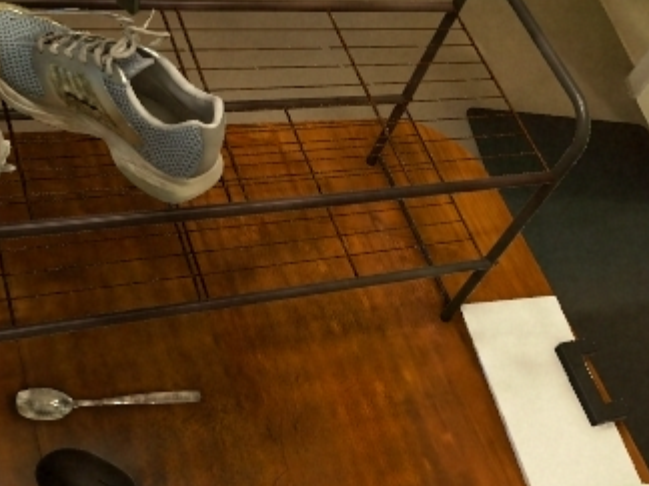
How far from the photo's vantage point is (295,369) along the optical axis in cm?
124.4

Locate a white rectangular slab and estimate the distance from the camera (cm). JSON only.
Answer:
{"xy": [557, 429], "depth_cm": 130.8}

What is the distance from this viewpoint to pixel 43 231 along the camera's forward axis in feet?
2.835

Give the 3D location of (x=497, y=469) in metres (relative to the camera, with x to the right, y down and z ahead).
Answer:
(0.220, 0.287, 1.252)

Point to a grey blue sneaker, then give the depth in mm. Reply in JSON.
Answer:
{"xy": [59, 91], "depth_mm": 892}

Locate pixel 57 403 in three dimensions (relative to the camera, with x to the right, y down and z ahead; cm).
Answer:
(-29.6, 17.7, 111.7)

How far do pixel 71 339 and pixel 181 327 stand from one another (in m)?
0.132

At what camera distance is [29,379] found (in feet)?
3.691

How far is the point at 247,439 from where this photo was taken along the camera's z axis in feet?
3.827

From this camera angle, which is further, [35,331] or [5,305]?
[5,305]

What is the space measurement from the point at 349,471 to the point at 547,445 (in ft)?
0.926

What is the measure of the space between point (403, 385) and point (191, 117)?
514mm

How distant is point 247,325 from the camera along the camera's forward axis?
1.260 m

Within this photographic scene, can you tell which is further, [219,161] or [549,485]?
[549,485]

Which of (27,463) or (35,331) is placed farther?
(27,463)

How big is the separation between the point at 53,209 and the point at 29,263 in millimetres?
89

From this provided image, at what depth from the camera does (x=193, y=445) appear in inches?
44.91

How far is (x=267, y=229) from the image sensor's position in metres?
1.363

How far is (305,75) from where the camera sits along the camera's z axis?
2.770 meters
